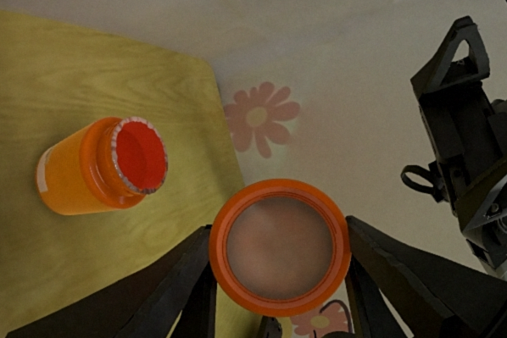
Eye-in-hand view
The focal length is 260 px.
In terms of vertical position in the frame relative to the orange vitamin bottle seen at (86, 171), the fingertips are further down.
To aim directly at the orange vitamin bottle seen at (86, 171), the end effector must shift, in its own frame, up.
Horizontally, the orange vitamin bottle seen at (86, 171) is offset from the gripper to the left.
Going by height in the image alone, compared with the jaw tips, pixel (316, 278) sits lower.
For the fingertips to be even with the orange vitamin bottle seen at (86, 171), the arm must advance 0.015 m.
